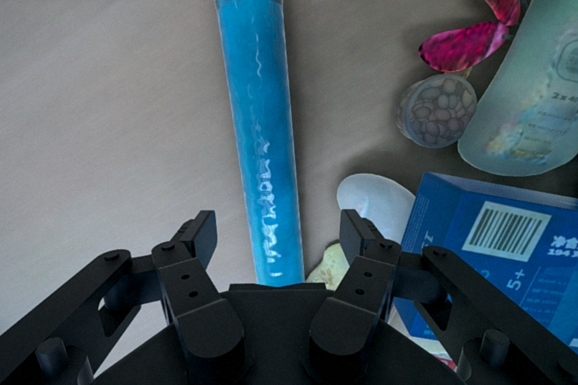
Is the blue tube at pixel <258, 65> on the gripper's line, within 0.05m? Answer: no
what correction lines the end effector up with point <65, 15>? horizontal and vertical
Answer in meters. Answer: left: 0.160m / up: 0.127m
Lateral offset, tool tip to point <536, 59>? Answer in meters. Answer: right: 0.169m
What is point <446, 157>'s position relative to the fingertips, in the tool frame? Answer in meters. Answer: right: 0.153m / up: 0.017m / forward: 0.102m
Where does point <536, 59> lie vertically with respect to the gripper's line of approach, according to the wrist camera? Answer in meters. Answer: up: 0.092m
